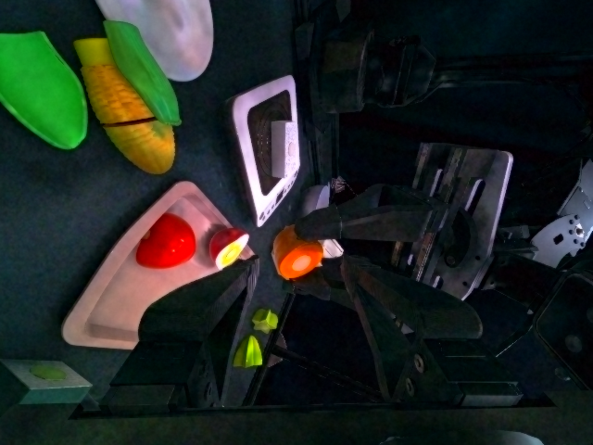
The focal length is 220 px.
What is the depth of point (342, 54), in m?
0.361
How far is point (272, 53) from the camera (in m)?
0.306
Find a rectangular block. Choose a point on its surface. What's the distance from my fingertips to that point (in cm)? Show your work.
Where the fingertips would meet: pixel (299, 259), depth ≈ 14.7 cm
Rectangular block: pixel (282, 131), depth ≈ 27.3 cm
Forward = object depth - fingertip depth = 27.3 - 14.7 = 12.6 cm
Right of the fingertips ≈ -2.0 cm
Down from the fingertips ≈ -14.0 cm
Distance = sqrt(forward^2 + right^2 + down^2) = sqrt(12.6^2 + (-2.0)^2 + (-14.0)^2) = 18.9 cm
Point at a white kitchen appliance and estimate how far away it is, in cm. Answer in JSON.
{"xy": [252, 176], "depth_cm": 26.5}
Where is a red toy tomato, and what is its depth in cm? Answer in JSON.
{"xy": [168, 247], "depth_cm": 18.3}
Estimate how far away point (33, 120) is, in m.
0.115
